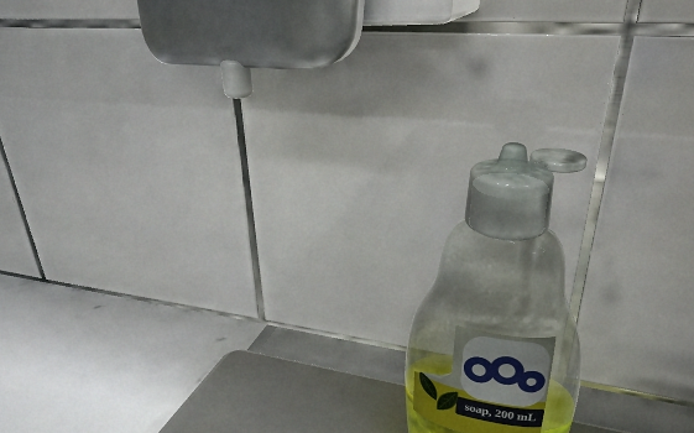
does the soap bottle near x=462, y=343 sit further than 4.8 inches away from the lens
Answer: Yes.
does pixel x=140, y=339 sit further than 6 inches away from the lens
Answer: Yes.
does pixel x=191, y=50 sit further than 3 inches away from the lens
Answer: Yes.
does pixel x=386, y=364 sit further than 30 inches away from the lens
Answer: No.
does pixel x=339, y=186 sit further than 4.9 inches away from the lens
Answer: Yes.
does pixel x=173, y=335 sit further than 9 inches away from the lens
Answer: Yes.
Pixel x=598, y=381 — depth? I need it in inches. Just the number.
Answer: 11.6
